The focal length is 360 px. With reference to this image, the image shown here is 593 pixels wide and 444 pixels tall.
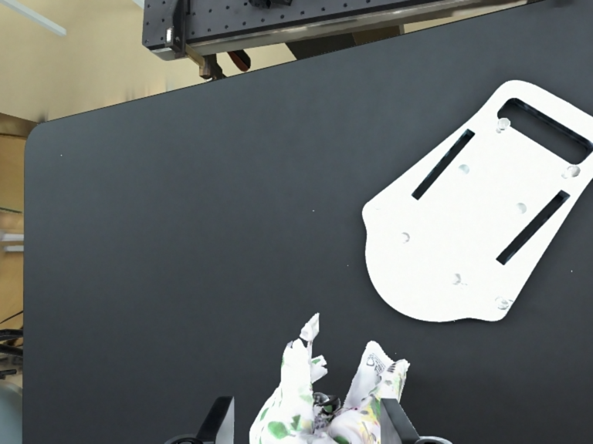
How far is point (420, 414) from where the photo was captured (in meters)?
0.422

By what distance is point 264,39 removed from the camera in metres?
0.546

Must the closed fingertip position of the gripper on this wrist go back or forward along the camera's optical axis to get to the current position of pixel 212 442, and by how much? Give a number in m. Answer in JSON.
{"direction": "back", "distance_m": 0.041}

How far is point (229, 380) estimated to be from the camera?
0.511m

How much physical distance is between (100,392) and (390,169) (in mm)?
576

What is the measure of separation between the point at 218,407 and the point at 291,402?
0.258 feet

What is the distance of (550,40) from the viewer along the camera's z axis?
39.6cm

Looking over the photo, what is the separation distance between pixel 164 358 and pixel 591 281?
21.87 inches

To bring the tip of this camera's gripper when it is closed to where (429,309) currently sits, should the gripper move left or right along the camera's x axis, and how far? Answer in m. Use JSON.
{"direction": "right", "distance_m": 0.145}

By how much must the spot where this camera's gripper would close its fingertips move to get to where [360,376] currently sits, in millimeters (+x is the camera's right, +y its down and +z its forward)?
(51, 49, 153)

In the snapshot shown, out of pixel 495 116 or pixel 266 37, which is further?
pixel 266 37

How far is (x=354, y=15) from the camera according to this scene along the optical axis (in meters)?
0.485

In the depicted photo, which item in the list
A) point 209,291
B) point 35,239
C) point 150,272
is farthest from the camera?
point 35,239

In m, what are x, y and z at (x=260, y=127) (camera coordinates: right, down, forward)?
(-0.051, -0.135, 0.516)

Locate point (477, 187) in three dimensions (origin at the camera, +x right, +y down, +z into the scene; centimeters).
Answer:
(19.8, -3.8, 39.5)

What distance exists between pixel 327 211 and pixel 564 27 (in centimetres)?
32.9

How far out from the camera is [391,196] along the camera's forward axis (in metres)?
0.427

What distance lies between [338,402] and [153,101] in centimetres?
53.2

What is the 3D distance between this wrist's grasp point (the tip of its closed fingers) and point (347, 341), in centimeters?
31.0

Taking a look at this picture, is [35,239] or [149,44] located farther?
[35,239]

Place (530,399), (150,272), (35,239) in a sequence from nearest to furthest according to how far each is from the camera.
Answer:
(530,399) → (150,272) → (35,239)

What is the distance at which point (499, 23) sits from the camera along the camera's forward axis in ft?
1.360

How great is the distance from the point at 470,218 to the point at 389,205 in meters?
0.088

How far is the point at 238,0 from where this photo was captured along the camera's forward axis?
536 mm

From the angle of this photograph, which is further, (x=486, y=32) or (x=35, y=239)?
(x=35, y=239)

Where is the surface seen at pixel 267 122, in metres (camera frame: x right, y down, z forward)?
(-0.041, -0.142, 0.512)

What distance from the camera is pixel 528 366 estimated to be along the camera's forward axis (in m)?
0.387
